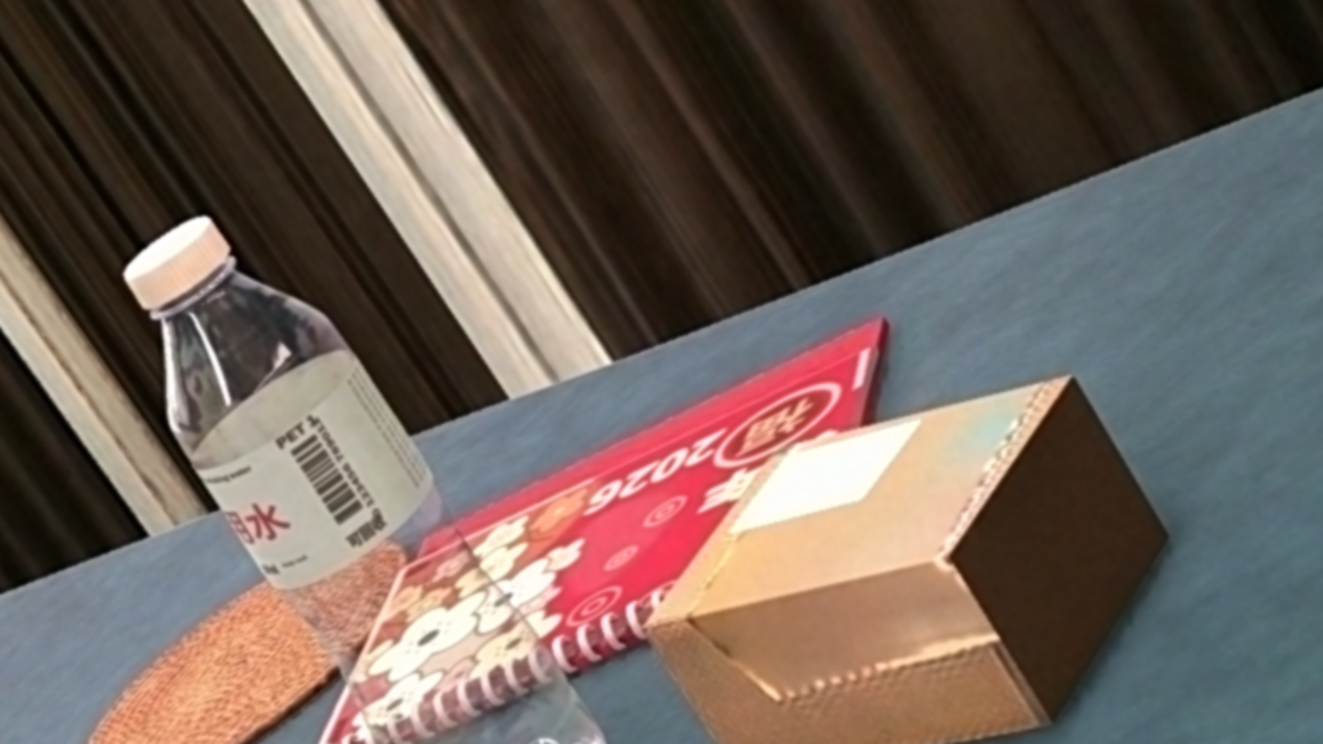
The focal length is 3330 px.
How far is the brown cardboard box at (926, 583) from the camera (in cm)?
95.3
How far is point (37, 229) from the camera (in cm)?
204.6
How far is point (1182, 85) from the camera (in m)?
1.745
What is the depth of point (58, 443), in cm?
213.8
